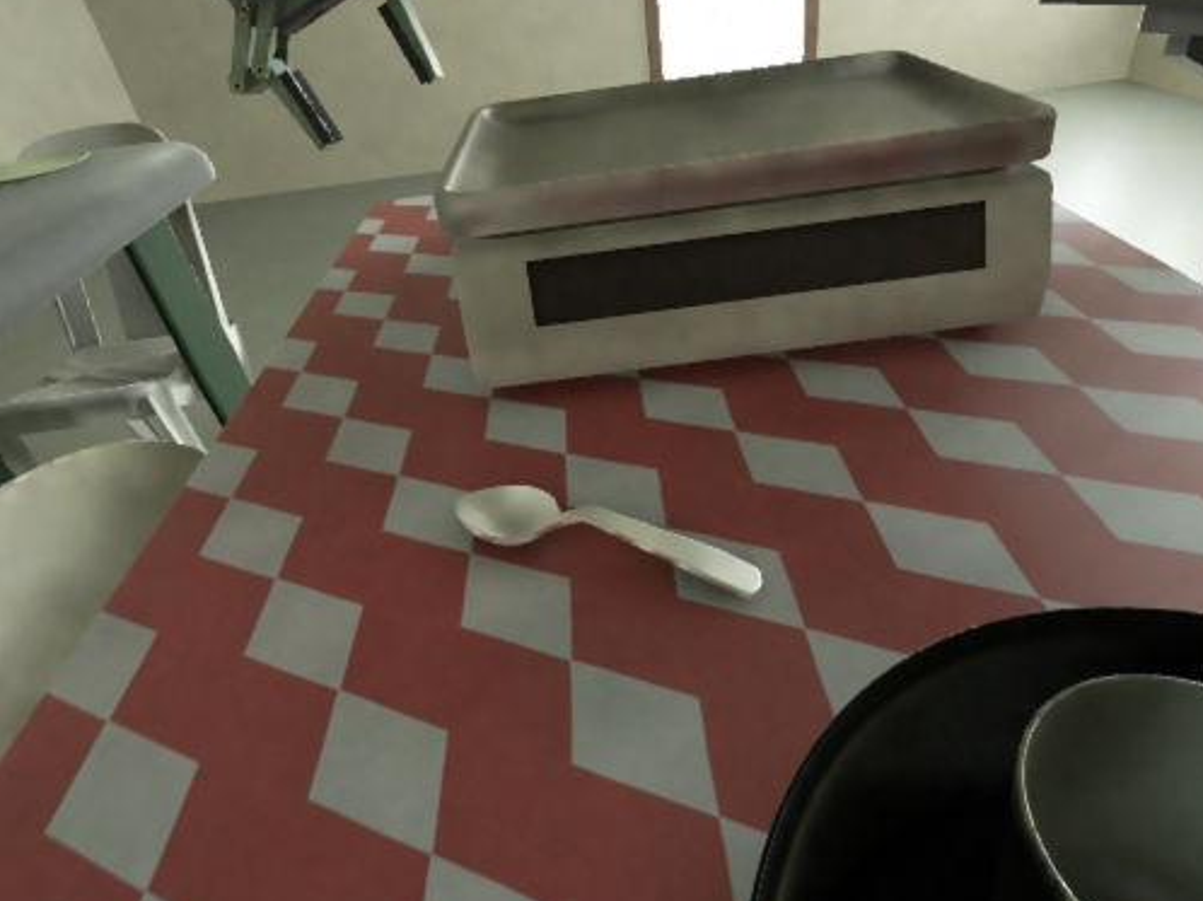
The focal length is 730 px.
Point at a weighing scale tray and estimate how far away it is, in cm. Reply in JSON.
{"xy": [757, 129], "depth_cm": 46.8}
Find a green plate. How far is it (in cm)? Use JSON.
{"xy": [30, 165], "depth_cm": 117.6}
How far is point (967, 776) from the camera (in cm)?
19.6
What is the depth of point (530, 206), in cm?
38.1
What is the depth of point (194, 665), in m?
0.292
